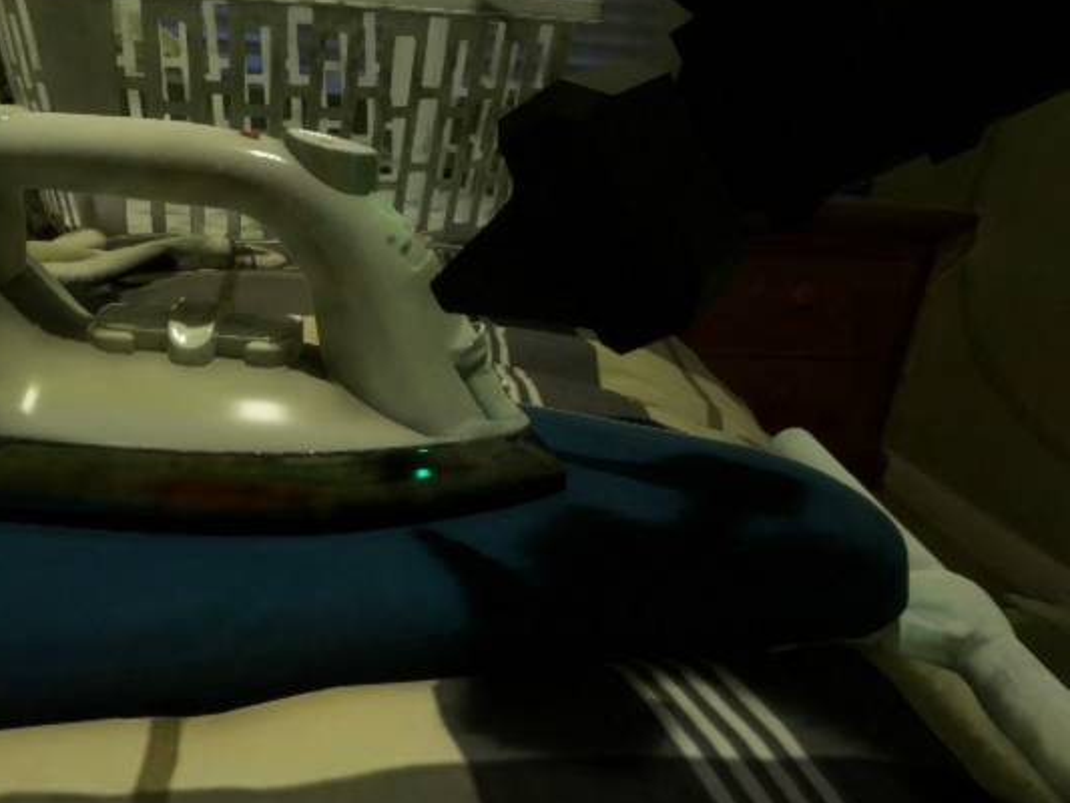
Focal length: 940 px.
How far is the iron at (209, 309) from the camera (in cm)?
31.3
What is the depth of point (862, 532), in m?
0.363
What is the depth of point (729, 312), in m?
1.901
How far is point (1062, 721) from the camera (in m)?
0.333
